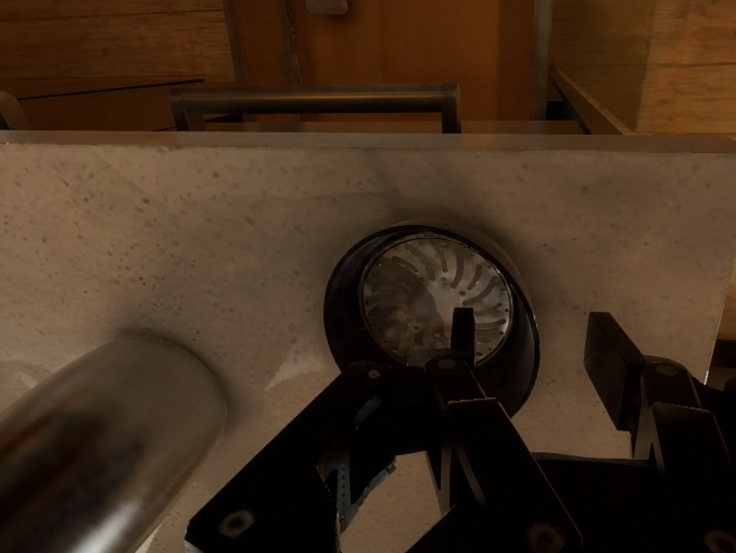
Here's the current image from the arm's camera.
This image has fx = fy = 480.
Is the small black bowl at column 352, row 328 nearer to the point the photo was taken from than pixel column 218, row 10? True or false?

true

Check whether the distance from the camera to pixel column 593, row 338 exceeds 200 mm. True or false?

false

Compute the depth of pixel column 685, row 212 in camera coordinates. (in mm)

around 163 mm

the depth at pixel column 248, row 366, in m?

around 0.264 m

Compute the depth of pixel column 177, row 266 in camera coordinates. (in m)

around 0.248 m

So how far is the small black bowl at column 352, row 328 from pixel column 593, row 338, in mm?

around 104 mm

